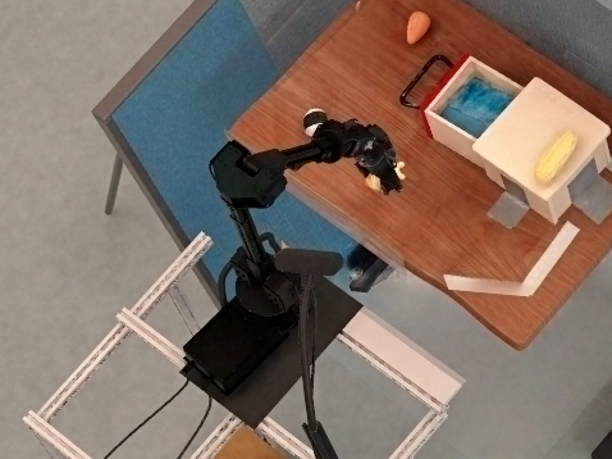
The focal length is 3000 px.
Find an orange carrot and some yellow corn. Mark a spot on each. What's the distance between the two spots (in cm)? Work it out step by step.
Orange carrot: at (421, 23), depth: about 467.9 cm
Yellow corn: at (542, 169), depth: about 439.7 cm
Offset across the image: about 28.2 cm
Depth offset = 467.9 - 439.7 = 28.2 cm
Distance = sqrt(offset across the image^2 + depth offset^2) = sqrt(28.2^2 + 28.2^2) = 39.9 cm
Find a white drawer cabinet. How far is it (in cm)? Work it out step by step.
Position in the image: (515, 146)
Opposite edges: (515, 183), (581, 107)
Span in the image = sqrt((581 - 515)^2 + (183 - 107)^2) = 101 px
Actual span: about 15.4 cm
Depth = focal length * actual span / span in the image = 3000 * 15.4 / 101 = 457.4 cm
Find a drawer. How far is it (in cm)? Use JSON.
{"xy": [455, 139], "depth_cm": 454.6}
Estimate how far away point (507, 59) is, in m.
4.652
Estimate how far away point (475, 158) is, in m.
4.555
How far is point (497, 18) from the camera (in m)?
4.675
